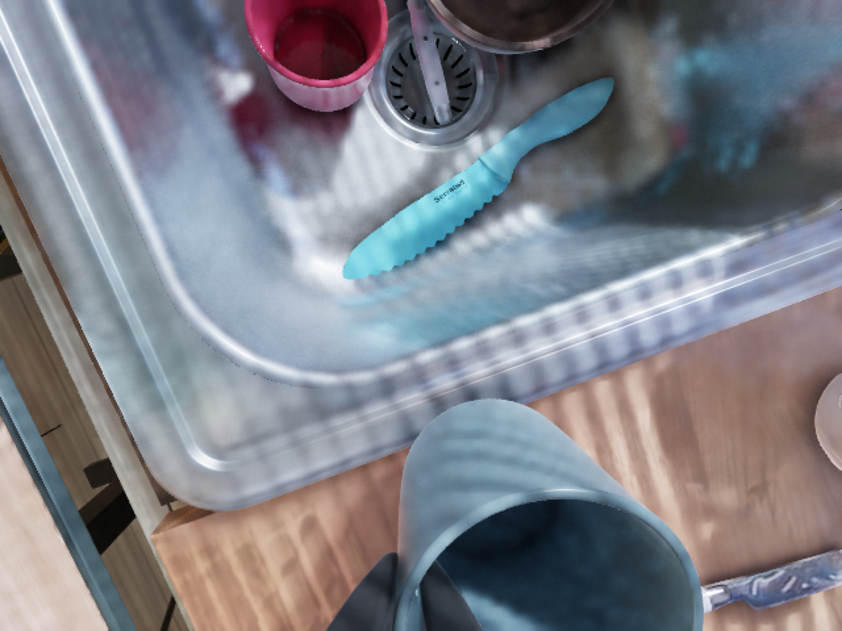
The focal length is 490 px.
the knife at (793, 580) lateral position vs fingertips: right: 22.1cm
Aim at the knife at (793, 580) image vertical direction: down
Up/down (gripper camera) from the tool axis to the blue knife at (409, 233): up
lateral move to align with the utensil at (420, 23): right: 0.4cm
approach-axis distance from the jaw tips to the blue knife at (409, 233): 27.0cm
forward gap from fingertips along the approach axis to the knife at (793, 580): 11.2cm
